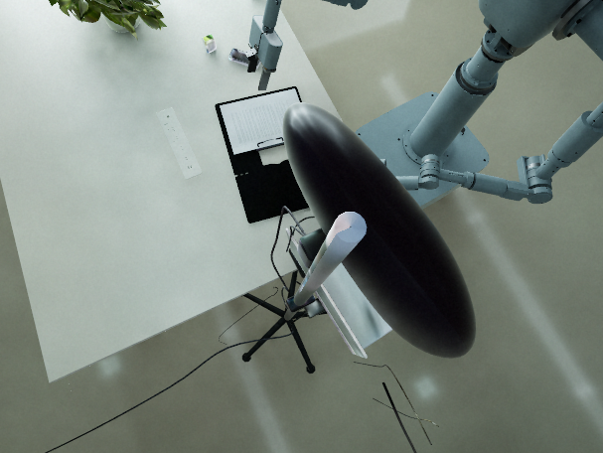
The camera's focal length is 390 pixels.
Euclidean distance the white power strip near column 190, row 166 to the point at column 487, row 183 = 3ft
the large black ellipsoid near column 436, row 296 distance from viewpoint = 2ft
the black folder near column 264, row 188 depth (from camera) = 5ft
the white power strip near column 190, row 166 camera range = 5ft
